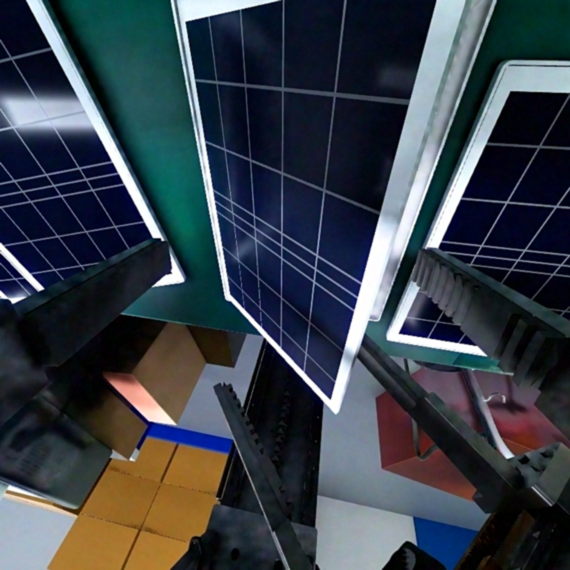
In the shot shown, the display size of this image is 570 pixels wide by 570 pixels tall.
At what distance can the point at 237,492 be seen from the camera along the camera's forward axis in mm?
394

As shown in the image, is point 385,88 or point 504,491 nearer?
point 385,88

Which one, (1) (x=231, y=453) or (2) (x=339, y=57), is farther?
(1) (x=231, y=453)

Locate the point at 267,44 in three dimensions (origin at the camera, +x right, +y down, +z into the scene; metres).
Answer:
(-0.007, -0.096, 0.103)

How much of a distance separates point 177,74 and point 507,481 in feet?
0.877

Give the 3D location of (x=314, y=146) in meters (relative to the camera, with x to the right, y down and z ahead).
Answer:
(0.012, -0.056, 0.105)

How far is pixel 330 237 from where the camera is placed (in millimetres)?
119

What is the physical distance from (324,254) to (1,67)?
0.784 feet

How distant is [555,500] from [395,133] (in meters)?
0.131

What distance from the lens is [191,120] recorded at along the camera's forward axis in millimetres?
183

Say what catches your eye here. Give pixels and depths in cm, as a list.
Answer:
- solar panel [298, 82]: 9.9 cm
- cardboard carton [168, 383]: 80.6 cm
- rectangular box [68, 398]: 45.2 cm

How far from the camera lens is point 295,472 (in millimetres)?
435

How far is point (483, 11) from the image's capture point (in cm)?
12.4

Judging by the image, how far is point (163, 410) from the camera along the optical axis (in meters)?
0.788

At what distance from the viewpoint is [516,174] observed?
160 mm

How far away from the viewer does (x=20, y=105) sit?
0.587 ft

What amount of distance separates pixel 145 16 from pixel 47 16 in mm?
57

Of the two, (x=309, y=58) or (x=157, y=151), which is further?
(x=157, y=151)
